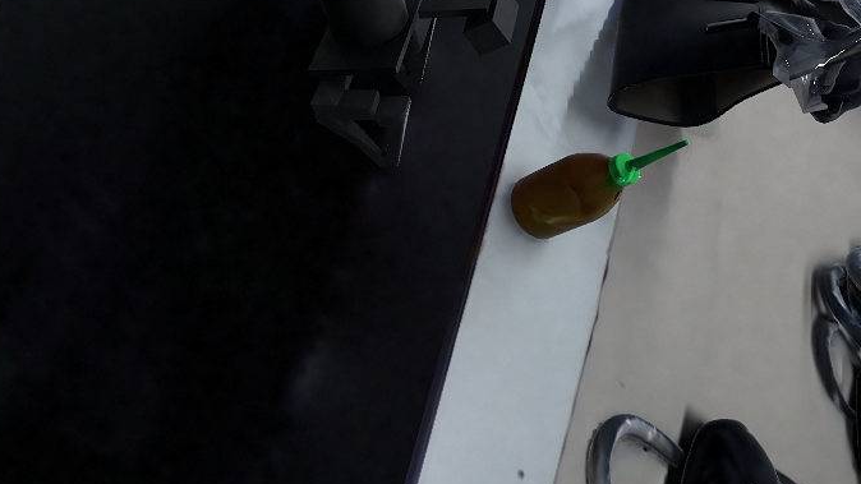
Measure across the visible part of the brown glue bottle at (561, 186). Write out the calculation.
Physical size ≈ 6.1 cm
Edge pixels: (552, 163), (579, 227)
Apparent size = √((579 - 552)² + (227 - 163)²) = 69 px
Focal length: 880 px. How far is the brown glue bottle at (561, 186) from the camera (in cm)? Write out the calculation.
Distance = focal length × physical size / apparent size = 880 × 6.1 / 69 = 77.8 cm
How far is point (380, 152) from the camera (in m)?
0.659
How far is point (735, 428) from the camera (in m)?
0.801
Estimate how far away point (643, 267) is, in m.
0.871
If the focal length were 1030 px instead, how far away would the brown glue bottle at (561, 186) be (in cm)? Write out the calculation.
Distance = focal length × physical size / apparent size = 1030 × 6.1 / 69 = 91.1 cm
